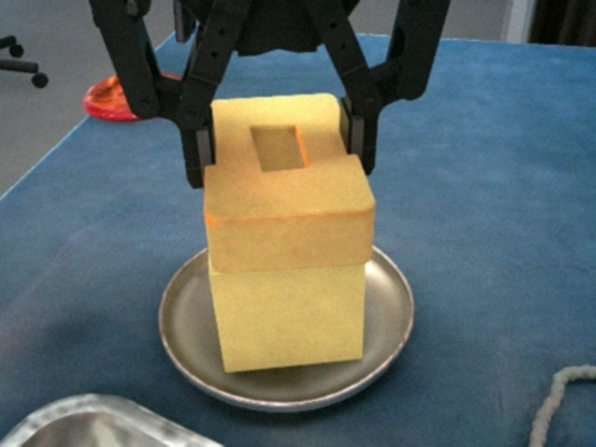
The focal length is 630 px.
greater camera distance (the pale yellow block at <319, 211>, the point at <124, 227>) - The point at <124, 227>.
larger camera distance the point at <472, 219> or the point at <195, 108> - The point at <472, 219>.
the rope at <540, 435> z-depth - 28 cm.
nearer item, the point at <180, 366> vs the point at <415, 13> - The point at <415, 13>.
